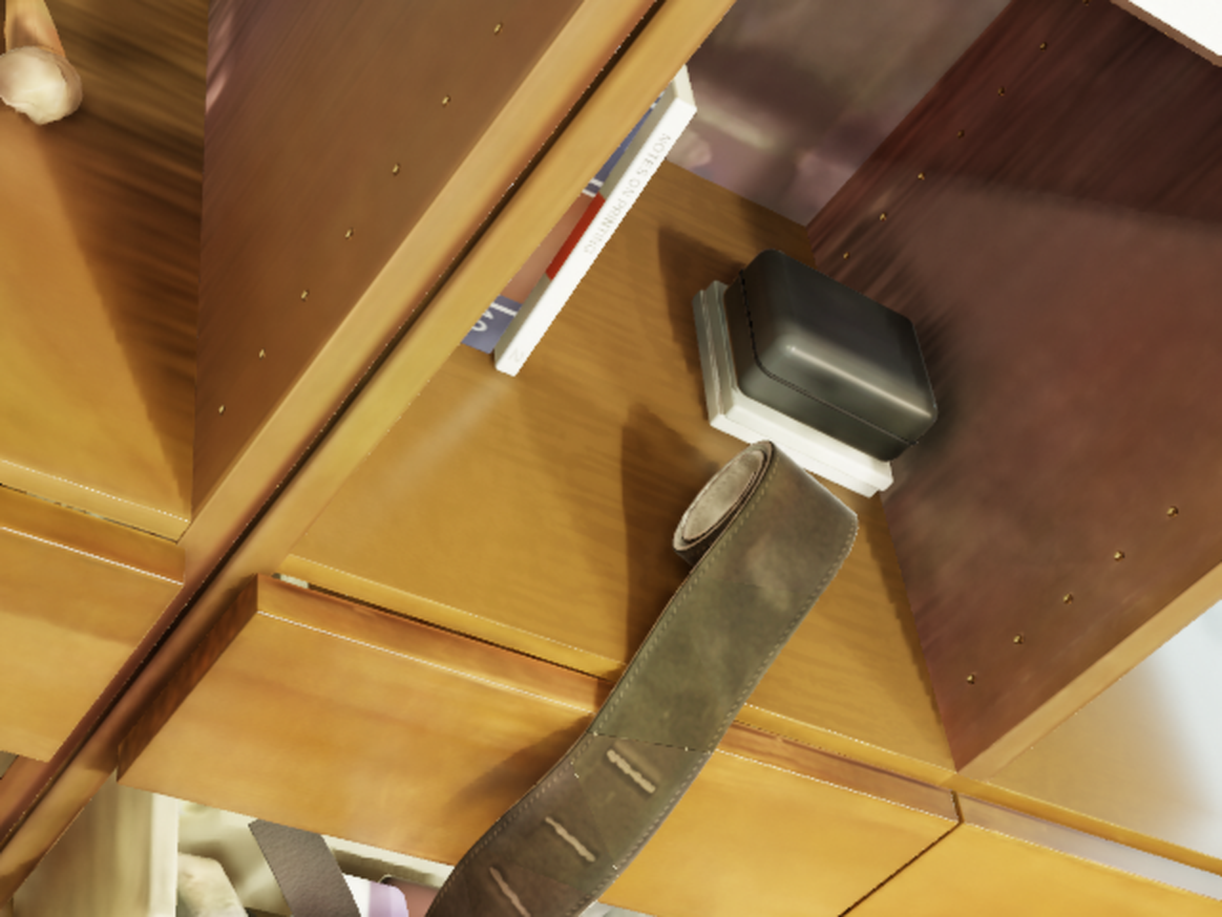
<question>Can you tell how far the black case seen at <879, 390> is from the camera? (in centimeters)</question>
<answer>96.7 cm</answer>
<question>Can you tell how far the belt seen at <762, 499> is from the camera? (in centimeters)</question>
<answer>84.4 cm</answer>
<question>Can you tell how far the white rectangular slab seen at <789, 434> is from the camera? (in centimeters)</question>
<answer>97.5 cm</answer>
